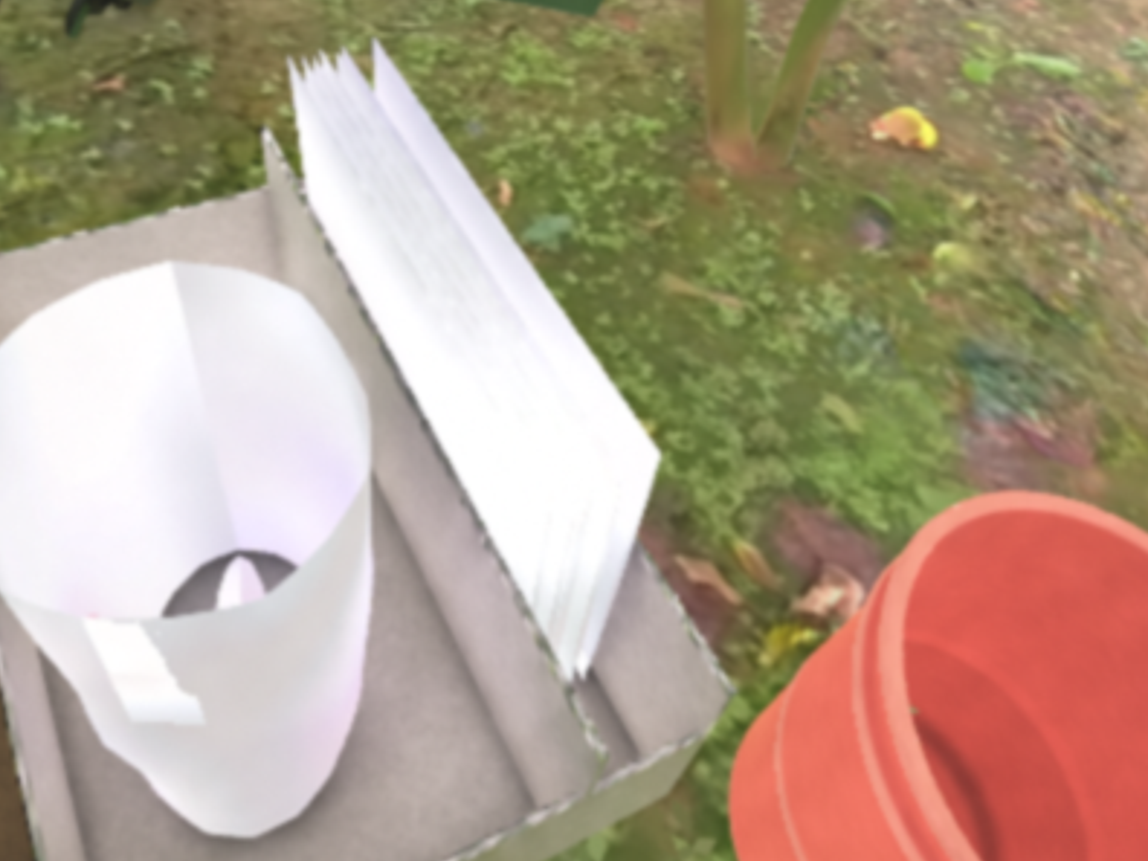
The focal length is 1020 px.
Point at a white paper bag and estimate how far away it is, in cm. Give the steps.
Position in the image: (129, 468)
Endpoints: (55, 303), (350, 729)
Span in the image = sqrt((350 - 55)**2 + (729 - 303)**2) = 518 px
True span ~ 14.6 cm
Depth = focal length * true span / span in the image = 1020 * 14.6 / 518 = 28.7 cm
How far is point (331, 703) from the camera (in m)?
0.28
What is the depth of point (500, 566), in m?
0.28
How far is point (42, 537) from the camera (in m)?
0.27
